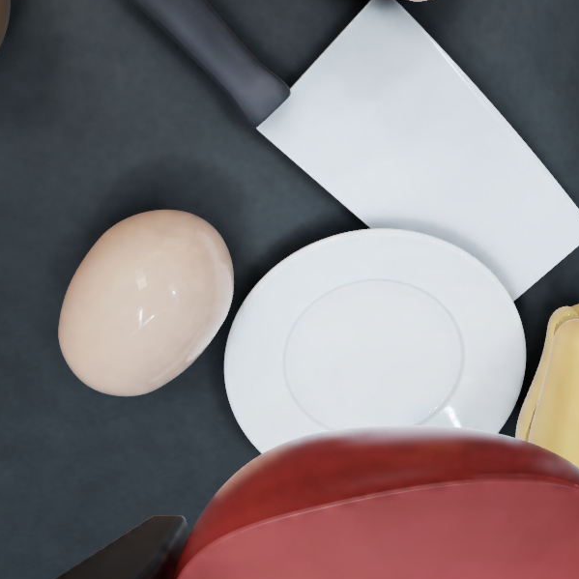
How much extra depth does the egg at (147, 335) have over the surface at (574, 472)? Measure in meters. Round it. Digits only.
0.12
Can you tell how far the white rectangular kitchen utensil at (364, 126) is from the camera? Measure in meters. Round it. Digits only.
0.20
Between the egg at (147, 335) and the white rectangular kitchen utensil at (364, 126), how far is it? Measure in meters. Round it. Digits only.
0.09
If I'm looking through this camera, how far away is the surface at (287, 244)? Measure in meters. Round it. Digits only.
0.22
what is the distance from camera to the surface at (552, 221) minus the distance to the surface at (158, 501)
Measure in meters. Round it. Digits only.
-0.04
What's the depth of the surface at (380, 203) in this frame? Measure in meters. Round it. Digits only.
0.21
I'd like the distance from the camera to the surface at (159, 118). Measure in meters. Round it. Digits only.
0.20
